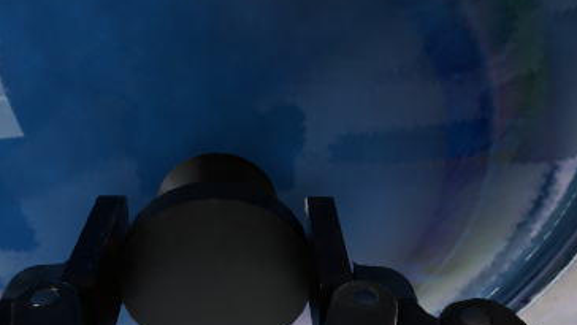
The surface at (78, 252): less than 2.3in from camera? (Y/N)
N
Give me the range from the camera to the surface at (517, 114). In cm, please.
20.3cm
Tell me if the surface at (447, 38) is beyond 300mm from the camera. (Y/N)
N
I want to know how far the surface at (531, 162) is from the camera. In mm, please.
219mm
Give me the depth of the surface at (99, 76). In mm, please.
164mm
